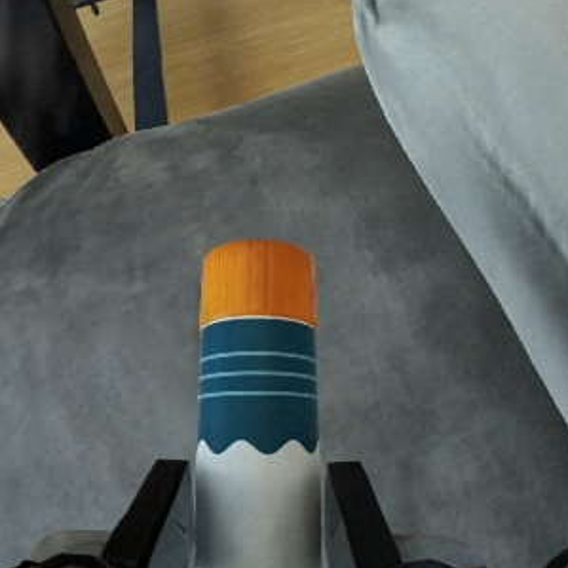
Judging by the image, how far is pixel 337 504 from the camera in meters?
0.07

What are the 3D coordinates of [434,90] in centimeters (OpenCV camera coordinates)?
(5.6, -6.9, 15.5)

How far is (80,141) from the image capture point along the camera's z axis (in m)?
0.41

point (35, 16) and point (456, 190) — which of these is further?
point (35, 16)

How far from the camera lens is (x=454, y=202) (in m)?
0.18

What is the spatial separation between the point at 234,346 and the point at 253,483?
27mm

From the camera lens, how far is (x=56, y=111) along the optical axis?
364 mm

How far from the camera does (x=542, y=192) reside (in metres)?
0.13

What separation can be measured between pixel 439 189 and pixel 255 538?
15.5 centimetres

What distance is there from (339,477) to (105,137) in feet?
1.35

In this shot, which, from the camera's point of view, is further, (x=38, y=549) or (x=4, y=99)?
(x=4, y=99)

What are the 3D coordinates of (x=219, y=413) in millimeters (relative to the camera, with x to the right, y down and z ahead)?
(-12, 26, 90)

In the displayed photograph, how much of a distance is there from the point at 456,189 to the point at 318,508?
133 mm

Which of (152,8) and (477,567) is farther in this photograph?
(152,8)

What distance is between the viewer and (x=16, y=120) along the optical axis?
358 mm

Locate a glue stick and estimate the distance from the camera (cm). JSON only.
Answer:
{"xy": [268, 415], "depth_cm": 8.8}

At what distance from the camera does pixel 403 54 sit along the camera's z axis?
0.522 ft

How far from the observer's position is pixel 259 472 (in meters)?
0.08
